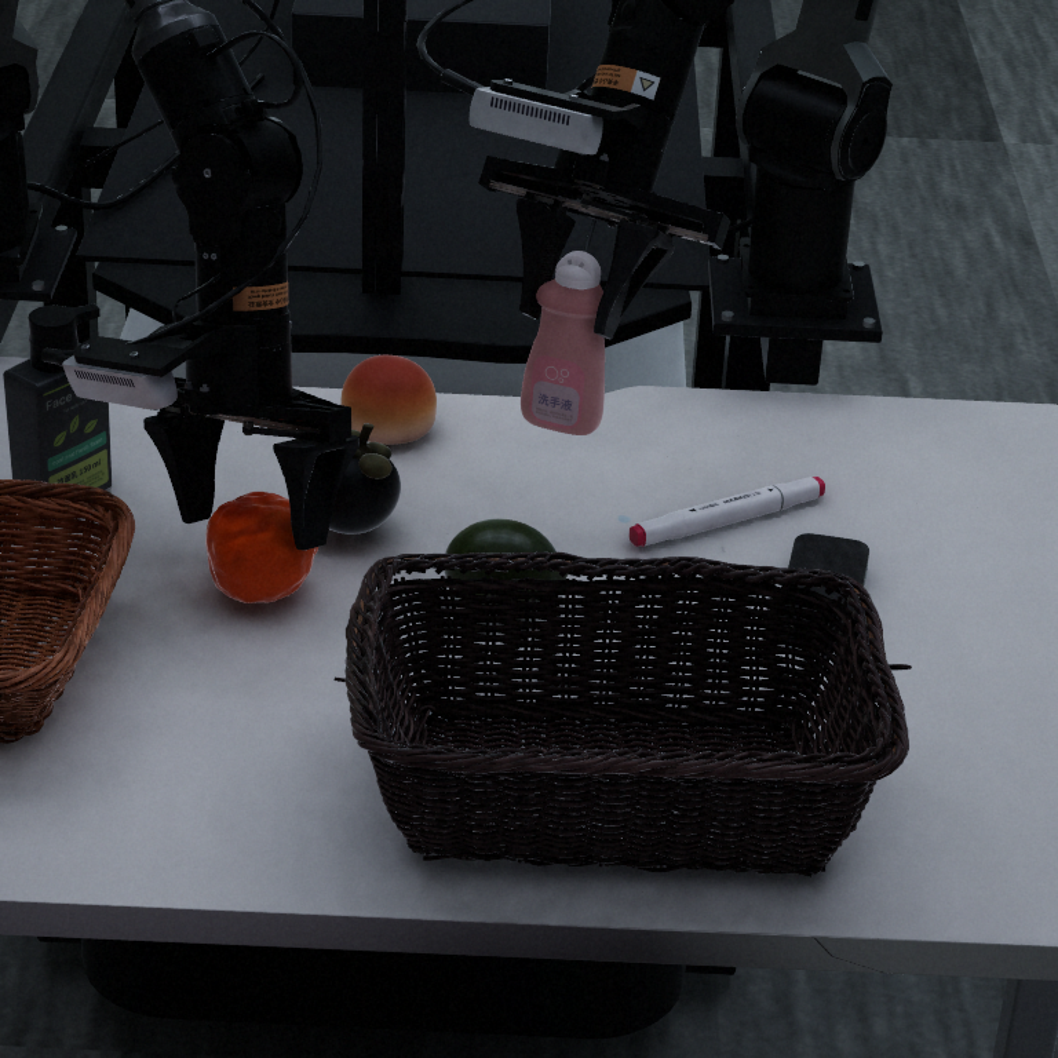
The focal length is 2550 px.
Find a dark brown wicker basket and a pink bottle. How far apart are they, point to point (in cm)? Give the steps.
Dark brown wicker basket: at (732, 836), depth ≈ 139.3 cm
Pink bottle: at (566, 389), depth ≈ 164.2 cm
Difference in the image plane ≈ 27.2 cm
Depth difference = 164.2 - 139.3 = 24.9 cm
Distance = √(difference in the image plane² + depth difference²) = √(27.2² + 24.9²) = 36.9 cm
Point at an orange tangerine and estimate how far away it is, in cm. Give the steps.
Pixel: (241, 544)
Opposite edges: (233, 500), (282, 597)
Apparent span = √((282 - 233)² + (597 - 500)²) = 109 px
True span ≈ 6.9 cm
Depth = focal length · true span / apparent span = 2550 · 6.9 / 109 = 161.4 cm
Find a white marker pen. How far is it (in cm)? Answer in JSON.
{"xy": [739, 509], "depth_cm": 172.9}
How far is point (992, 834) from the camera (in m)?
1.463
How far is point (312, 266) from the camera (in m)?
2.000
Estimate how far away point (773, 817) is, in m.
1.385
